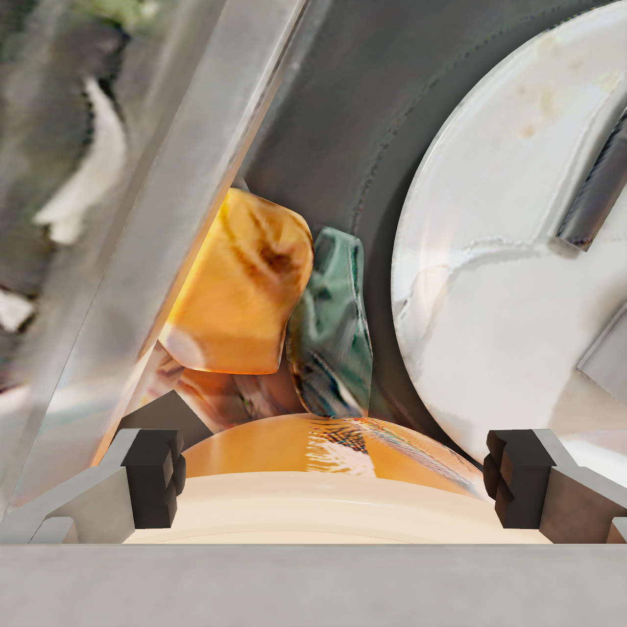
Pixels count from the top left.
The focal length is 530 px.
Query: Camera distance of the surface at column 464, row 188?
[1] 1.292 meters
[2] 0.272 meters
[3] 0.593 meters
Result: [2]
Query: The green rag located at column 339, row 309 closer than the surface at column 391, row 564?
[1] No
[2] Yes
Result: [1]
Query: What's the as-the-crow-flies distance from the black utensil handle located at column 592, row 211 to the green rag located at column 339, row 309?
[1] 0.140 meters
[2] 0.085 meters
Result: [1]
Query: In this picture, how far from the camera is the black utensil handle located at column 592, row 211?
[1] 0.126 meters
[2] 0.275 meters
[3] 0.058 meters
Result: [2]
Query: How far would I have to move to get from the surface at column 464, row 188 to the surface at column 616, row 156 in a straight line?
[1] 0.128 meters
[2] 0.217 meters
[3] 0.368 meters
[4] 0.076 meters
Result: [4]
